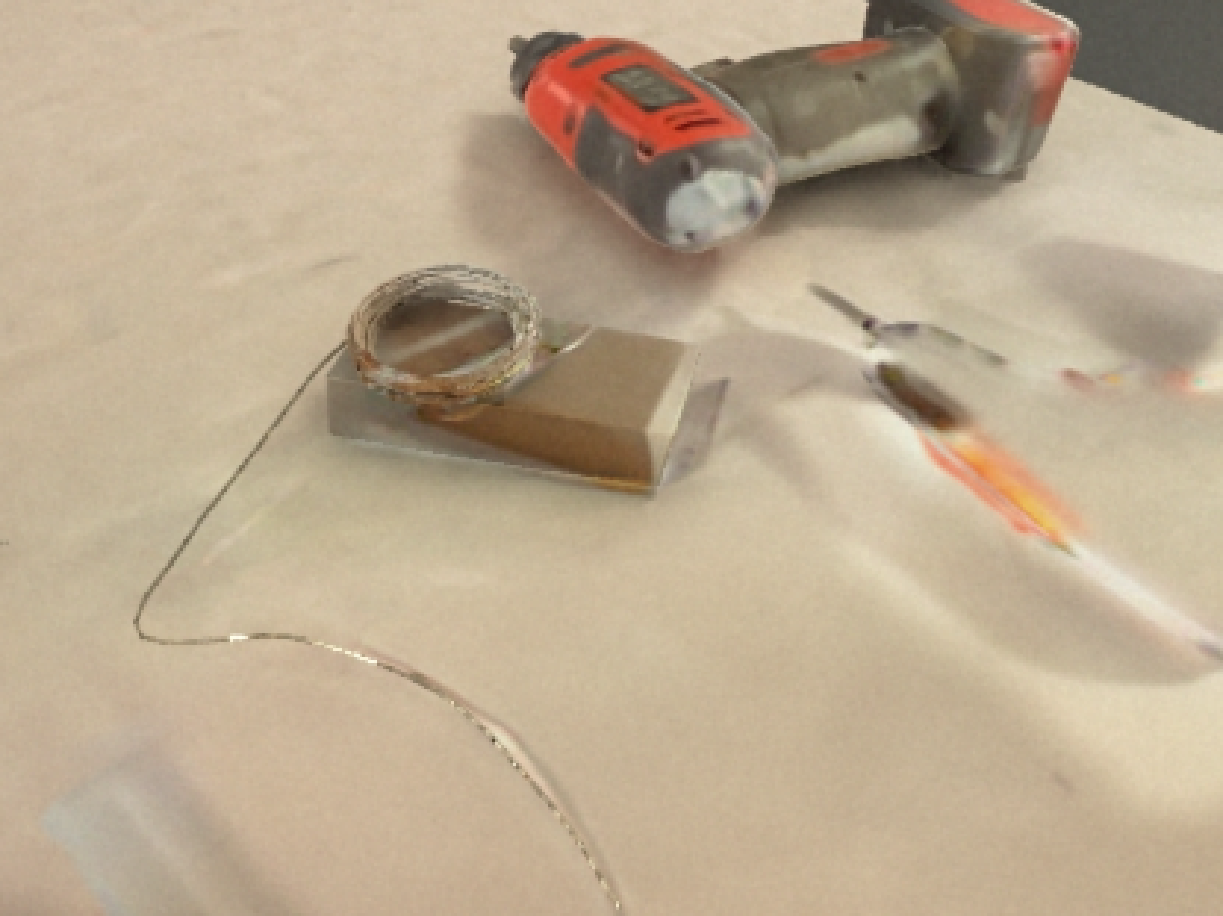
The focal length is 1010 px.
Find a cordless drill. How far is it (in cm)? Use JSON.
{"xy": [726, 119], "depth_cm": 32.7}
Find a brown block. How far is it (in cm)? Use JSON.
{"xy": [635, 410], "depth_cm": 26.9}
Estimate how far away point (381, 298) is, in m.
0.283
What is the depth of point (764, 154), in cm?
32.4
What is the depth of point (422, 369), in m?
0.275
